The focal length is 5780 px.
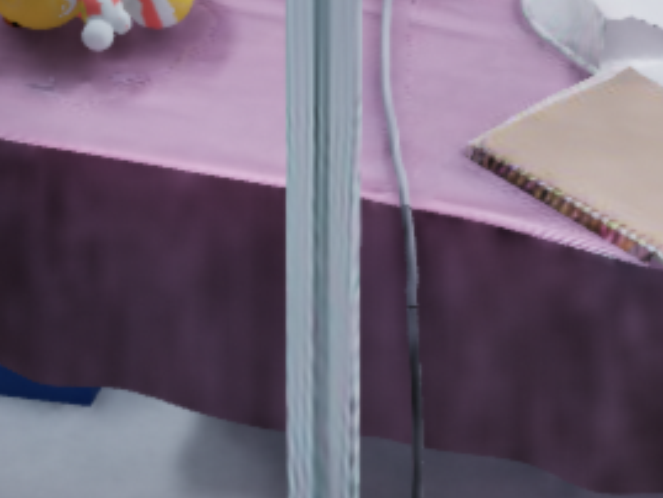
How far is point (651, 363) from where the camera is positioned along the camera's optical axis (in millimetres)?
3734

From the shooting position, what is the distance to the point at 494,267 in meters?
3.744

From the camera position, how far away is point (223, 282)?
12.473 feet

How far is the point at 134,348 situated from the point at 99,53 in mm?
210

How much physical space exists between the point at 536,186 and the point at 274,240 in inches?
6.86

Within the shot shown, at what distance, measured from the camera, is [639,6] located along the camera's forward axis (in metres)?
3.935

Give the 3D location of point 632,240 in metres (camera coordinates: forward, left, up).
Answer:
(3.719, -0.193, 0.006)

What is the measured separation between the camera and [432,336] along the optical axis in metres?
3.785

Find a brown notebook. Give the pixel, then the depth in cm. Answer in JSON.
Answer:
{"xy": [632, 144], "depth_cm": 380.8}

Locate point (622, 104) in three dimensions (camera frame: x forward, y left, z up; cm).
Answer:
(385.0, -19.4, 9.6)

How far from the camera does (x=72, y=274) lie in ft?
12.593

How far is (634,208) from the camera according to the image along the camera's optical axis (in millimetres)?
3744

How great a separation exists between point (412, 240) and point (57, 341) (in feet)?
0.894

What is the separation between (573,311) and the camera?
3.735 meters

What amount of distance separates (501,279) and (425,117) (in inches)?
6.28
